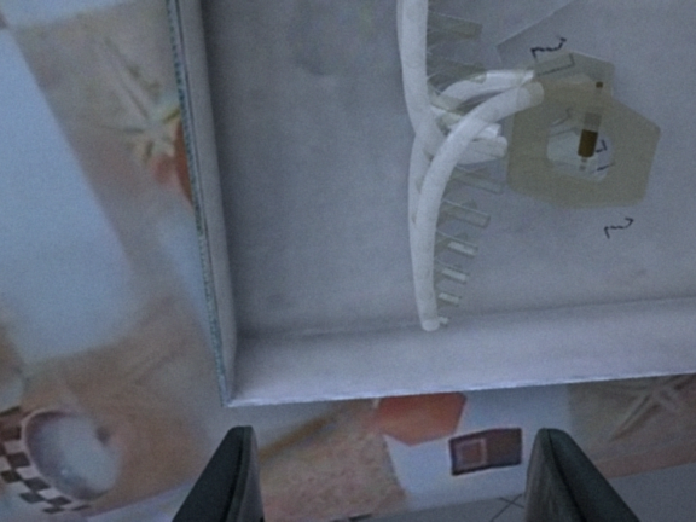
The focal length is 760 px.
Does the gap between the lens and the surface at (665, 86) exceed 40 centimetres?
A. No
B. Yes
A.
how far apart the surface at (671, 67) and the surface at (299, 156)
A. 17 centimetres
B. 10 centimetres
B.
Depth estimate for the surface at (671, 67), please.
A. 30 centimetres
B. 19 centimetres
B.
Could you work out the distance between the surface at (481, 247) and the surface at (666, 139)?
A. 3 centimetres
B. 6 centimetres
B.
please estimate depth for the surface at (481, 247)
A. 22 centimetres
B. 14 centimetres
C. 9 centimetres
D. 6 centimetres
A.
Could you check if the surface at (224, 309) is closer to the camera than 34 centimetres?
A. No
B. Yes
B.
If I'm looking through this camera, how far away is the surface at (666, 139)?
A. 9 centimetres
B. 20 centimetres
B.
